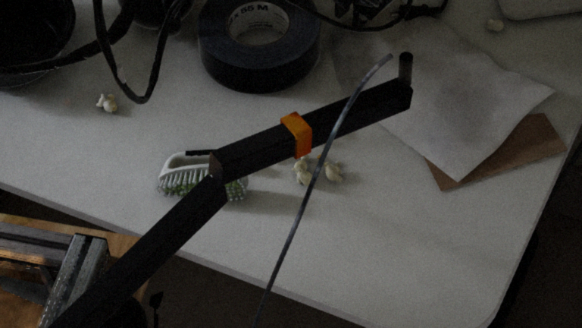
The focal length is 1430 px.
How far into the scene is the brown sheet at (542, 134), counting from the camera, in cm? Return JSON. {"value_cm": 172}
How far off is the black power cord at (428, 12) from point (414, 272), in cm? Return JSON. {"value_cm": 39}
Now determine: point (97, 322) or point (458, 99), which is farther from the camera? Return JSON. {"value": "point (458, 99)"}
Does the gap between the lens and the black power cord at (428, 12) exceed 300 cm? Return JSON. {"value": false}
